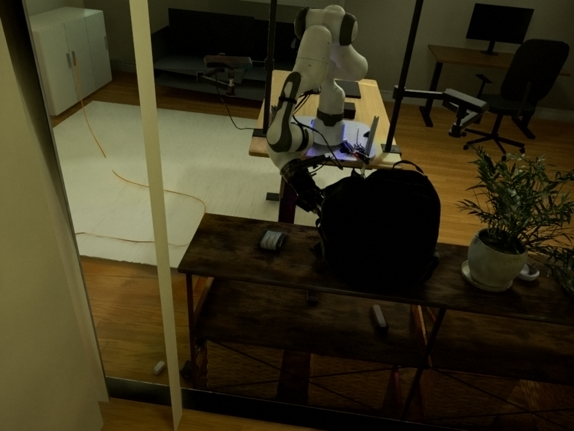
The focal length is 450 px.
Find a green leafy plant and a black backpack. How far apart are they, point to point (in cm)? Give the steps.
Green leafy plant: at (486, 252), depth: about 144.5 cm
Black backpack: at (388, 242), depth: about 133.1 cm
Offset across the image: about 34.4 cm
Depth offset = 144.5 - 133.1 = 11.4 cm
Straight-line distance = sqrt(offset across the image^2 + depth offset^2) = sqrt(34.4^2 + 11.4^2) = 36.2 cm
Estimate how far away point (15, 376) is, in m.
1.18
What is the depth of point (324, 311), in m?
1.81
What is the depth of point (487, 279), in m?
1.49
